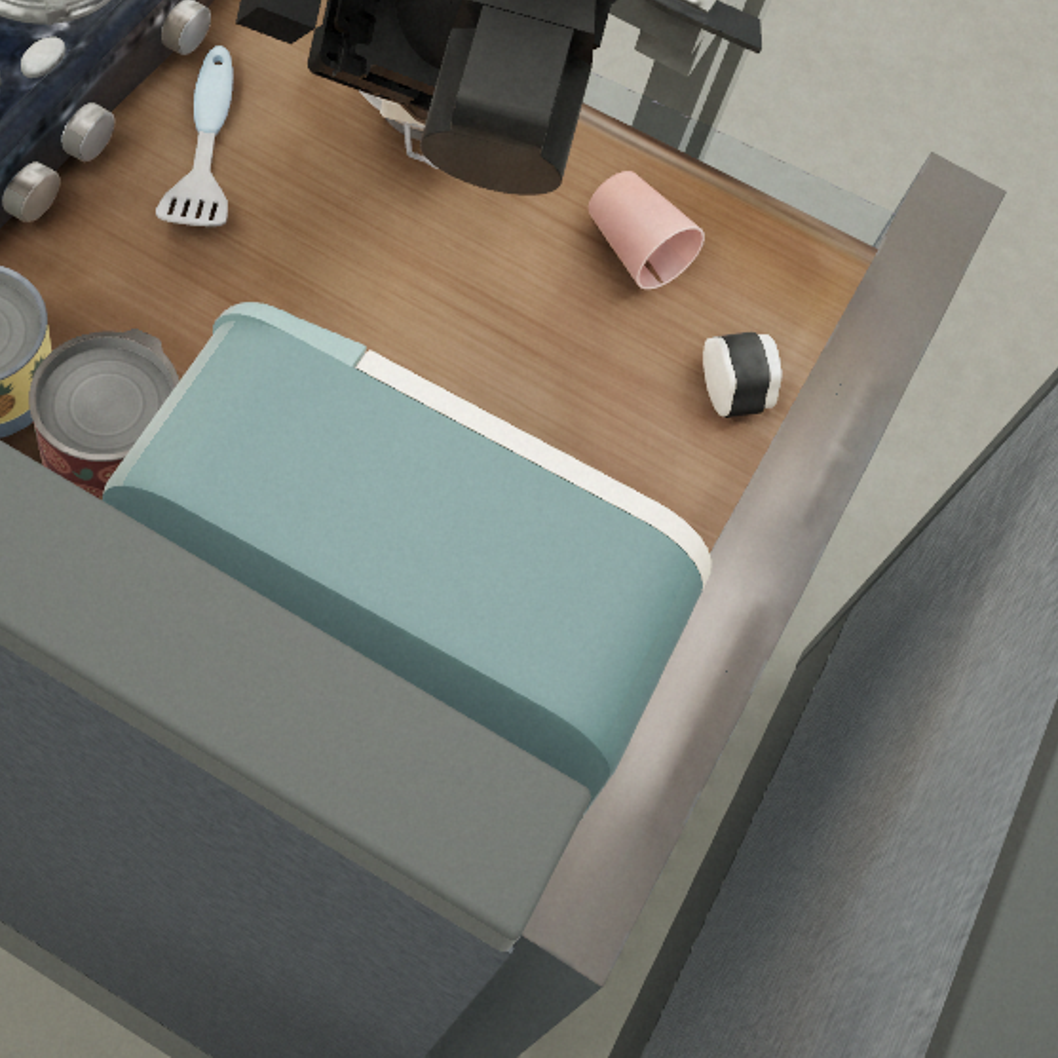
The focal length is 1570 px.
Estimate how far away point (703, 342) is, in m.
0.81
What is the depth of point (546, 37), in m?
0.58
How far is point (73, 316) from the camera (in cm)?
76.7
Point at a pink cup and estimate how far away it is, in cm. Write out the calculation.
Position in the image: (635, 206)
Edges: (598, 186), (683, 271)
Size in the image = √((683 − 598)² + (271 − 186)²) = 120 px
True size ≈ 6.4 cm
Distance = focal length × true size / size in the image = 1570 × 6.4 / 120 = 83.7 cm
